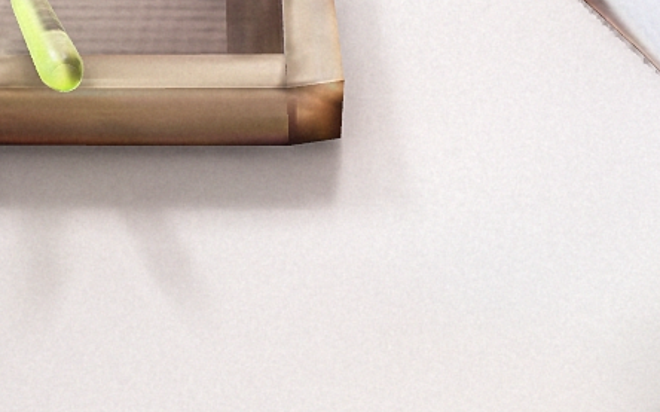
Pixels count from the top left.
Q: i need the depth for pixel (155,220)
A: Approximately 0.207 m
Q: As seen in the photo, which lies farther from the camera: pixel (565,58) or pixel (590,243)?
A: Pixel (565,58)
Q: how far away is pixel (95,333) from the camera in this shot
A: Approximately 0.187 m
Q: How far does the camera sit from pixel (590,360)?
A: Approximately 0.187 m
Q: Quick one: depth of pixel (360,174)?
A: Approximately 0.218 m
